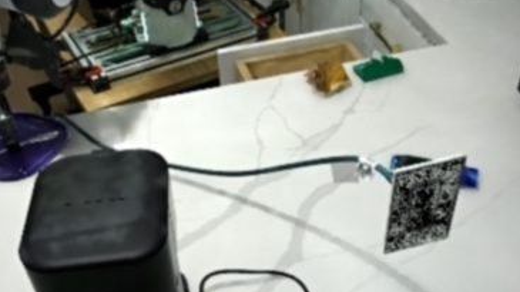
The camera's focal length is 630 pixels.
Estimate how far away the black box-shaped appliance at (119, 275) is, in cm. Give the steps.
Real size ≈ 14.3 cm
Edge pixels: (34, 290), (179, 265)
Apparent size = √((179 − 34)² + (290 − 265)²) = 147 px
Depth = focal length × real size ÷ apparent size = 630 × 14.3 ÷ 147 = 61.3 cm
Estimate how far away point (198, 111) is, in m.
1.186
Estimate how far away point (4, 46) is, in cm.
99.1
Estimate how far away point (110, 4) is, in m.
1.715
